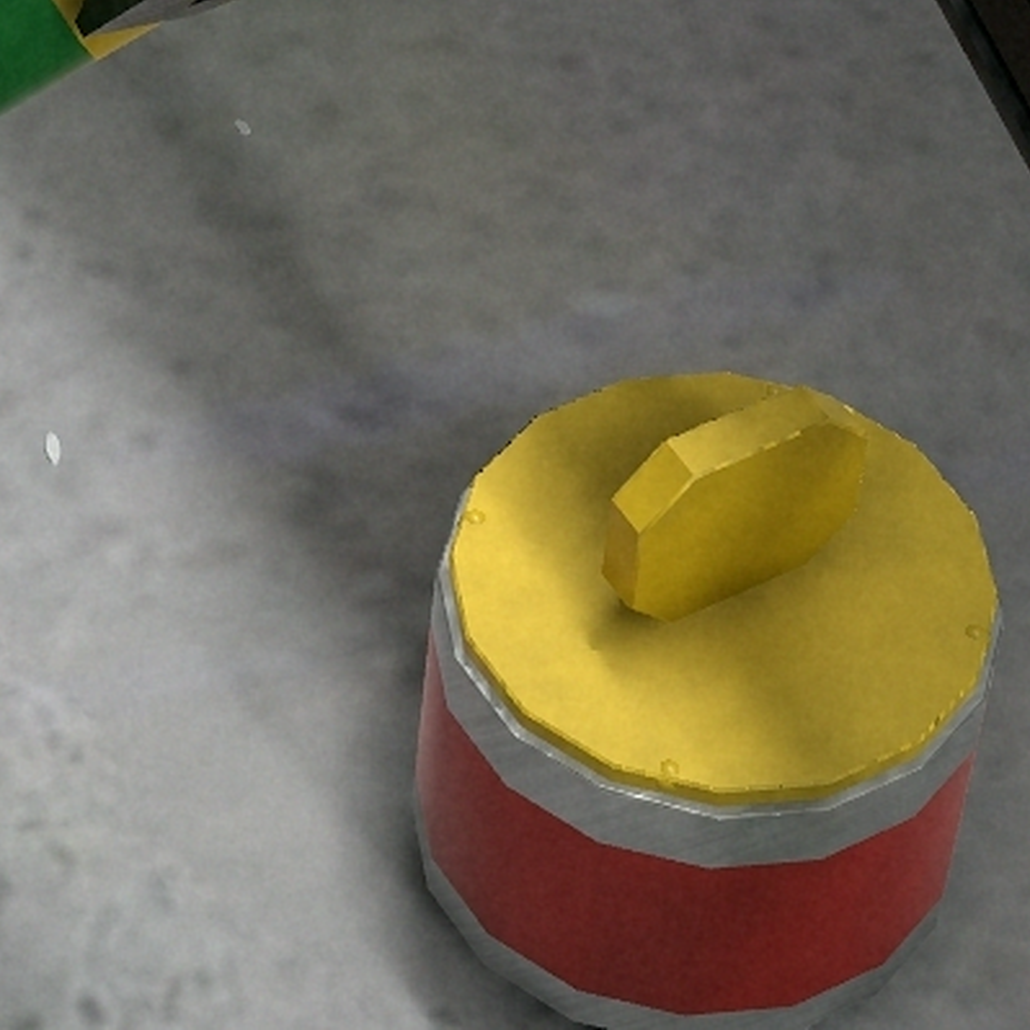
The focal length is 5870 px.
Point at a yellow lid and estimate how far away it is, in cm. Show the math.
Location: (687, 525)
Opposite edges: (457, 524), (988, 649)
Apparent size = √((988 − 457)² + (649 − 524)²) = 546 px
Physical size ≈ 4.8 cm
Depth = focal length × physical size / apparent size = 5870 × 4.8 / 546 = 51.6 cm
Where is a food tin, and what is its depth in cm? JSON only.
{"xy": [592, 878], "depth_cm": 51.8}
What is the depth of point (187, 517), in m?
0.572
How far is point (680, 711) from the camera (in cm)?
51.1
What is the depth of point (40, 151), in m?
0.603
